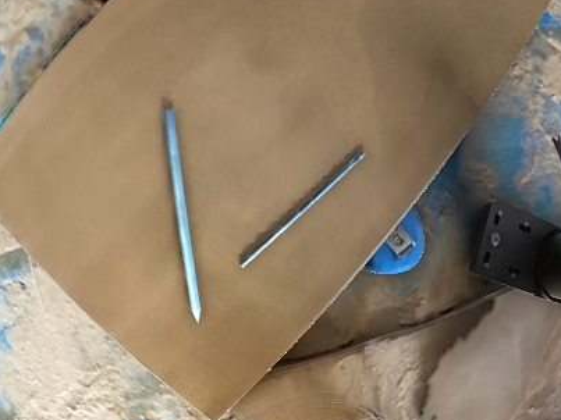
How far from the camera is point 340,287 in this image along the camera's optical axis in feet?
0.91

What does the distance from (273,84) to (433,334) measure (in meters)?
0.25

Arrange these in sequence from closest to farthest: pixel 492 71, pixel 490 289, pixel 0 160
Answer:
pixel 0 160
pixel 492 71
pixel 490 289

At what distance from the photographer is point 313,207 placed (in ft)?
0.91

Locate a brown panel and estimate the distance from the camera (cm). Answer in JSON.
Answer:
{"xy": [304, 14], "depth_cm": 28.2}

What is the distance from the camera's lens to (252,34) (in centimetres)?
27.9

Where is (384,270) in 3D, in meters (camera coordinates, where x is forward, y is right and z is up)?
(0.316, 0.087, -0.049)

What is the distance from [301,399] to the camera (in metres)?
0.31

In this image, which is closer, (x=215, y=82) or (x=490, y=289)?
(x=215, y=82)

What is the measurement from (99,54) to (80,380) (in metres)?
0.30

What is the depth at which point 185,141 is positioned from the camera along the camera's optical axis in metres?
0.27

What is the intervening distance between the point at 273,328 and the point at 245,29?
224 millimetres

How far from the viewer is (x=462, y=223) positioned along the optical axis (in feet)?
1.12

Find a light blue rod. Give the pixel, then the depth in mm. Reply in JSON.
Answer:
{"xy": [170, 118], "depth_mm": 267}

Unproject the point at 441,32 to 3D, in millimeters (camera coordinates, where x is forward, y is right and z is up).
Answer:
(288, 137, 148)

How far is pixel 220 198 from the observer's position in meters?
0.27

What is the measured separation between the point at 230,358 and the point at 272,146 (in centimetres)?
15.6

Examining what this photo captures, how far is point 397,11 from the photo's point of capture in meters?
0.29

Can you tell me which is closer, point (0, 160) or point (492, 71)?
point (0, 160)
